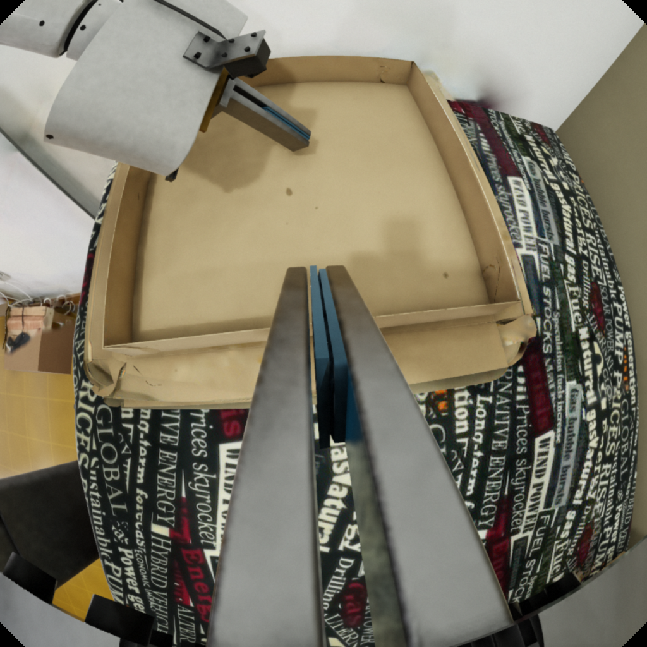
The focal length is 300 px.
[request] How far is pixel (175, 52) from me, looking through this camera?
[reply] about 114 millimeters
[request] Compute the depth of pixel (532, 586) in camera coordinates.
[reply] about 212 millimeters
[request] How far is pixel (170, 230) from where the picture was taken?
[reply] about 237 millimeters
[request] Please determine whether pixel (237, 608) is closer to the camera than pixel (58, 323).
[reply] yes
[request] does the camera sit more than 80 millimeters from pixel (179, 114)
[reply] yes
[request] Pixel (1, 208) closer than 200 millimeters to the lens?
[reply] no
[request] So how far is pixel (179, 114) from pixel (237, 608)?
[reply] about 195 millimeters
